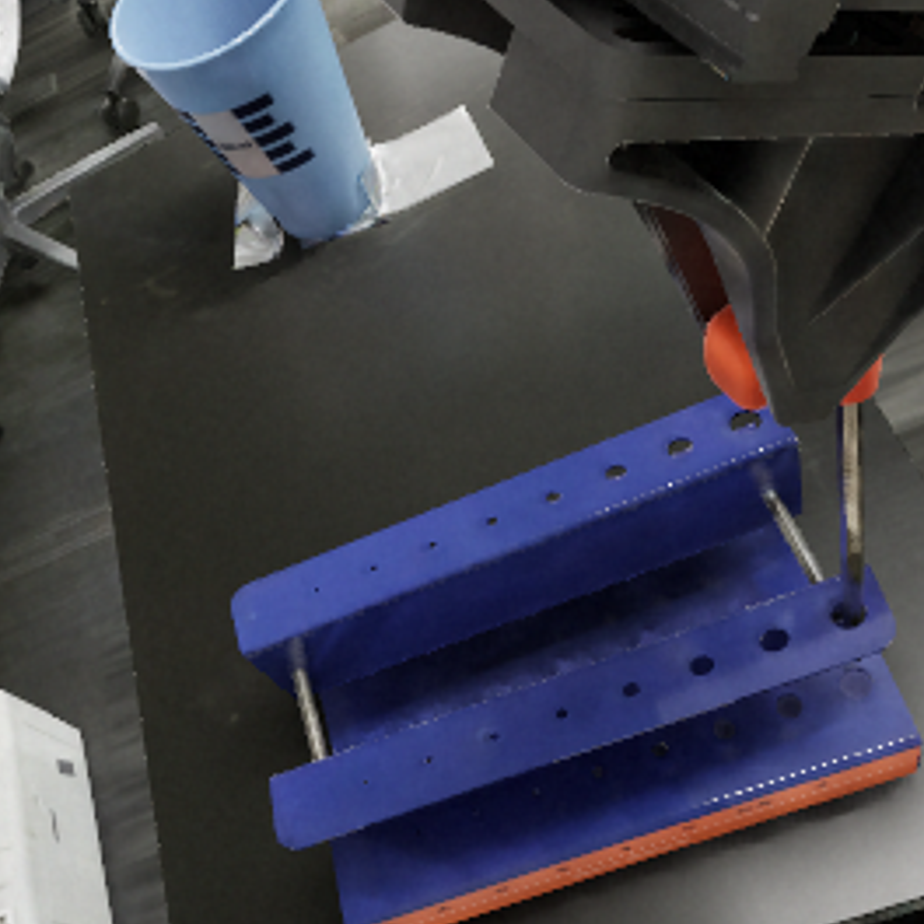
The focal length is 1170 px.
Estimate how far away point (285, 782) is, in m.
0.368
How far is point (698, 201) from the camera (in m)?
0.145
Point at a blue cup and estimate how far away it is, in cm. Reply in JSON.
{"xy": [204, 43], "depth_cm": 55.0}
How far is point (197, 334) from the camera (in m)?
0.591
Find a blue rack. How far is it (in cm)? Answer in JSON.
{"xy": [544, 705], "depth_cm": 34.9}
